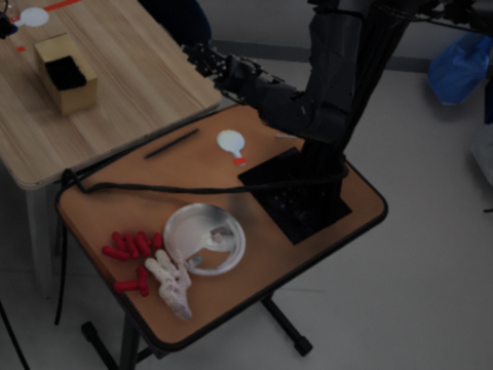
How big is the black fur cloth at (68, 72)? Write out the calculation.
Actual size: about 7.4 cm
Edges: (50, 78), (79, 69)
Size in pixels = sqrt((79 - 50)^2 + (78 - 69)^2) = 30 px
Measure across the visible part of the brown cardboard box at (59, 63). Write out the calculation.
Actual size: about 20.4 cm
Edges: (45, 39), (87, 107)
Size in pixels = sqrt((87 - 45)^2 + (107 - 39)^2) = 80 px
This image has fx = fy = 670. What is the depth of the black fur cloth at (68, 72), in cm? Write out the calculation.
Depth = focal length * actual size / size in pixels = 670 * 7.4 / 30 = 165.3 cm
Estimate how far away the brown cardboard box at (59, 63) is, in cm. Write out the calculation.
Depth = focal length * actual size / size in pixels = 670 * 20.4 / 80 = 170.8 cm
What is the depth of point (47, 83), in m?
1.72
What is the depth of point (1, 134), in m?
1.65
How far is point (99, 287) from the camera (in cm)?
224.3
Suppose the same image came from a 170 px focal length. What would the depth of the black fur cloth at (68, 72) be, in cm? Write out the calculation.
Depth = focal length * actual size / size in pixels = 170 * 7.4 / 30 = 41.9 cm
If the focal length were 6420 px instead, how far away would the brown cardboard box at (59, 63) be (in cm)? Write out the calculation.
Depth = focal length * actual size / size in pixels = 6420 * 20.4 / 80 = 1637.1 cm
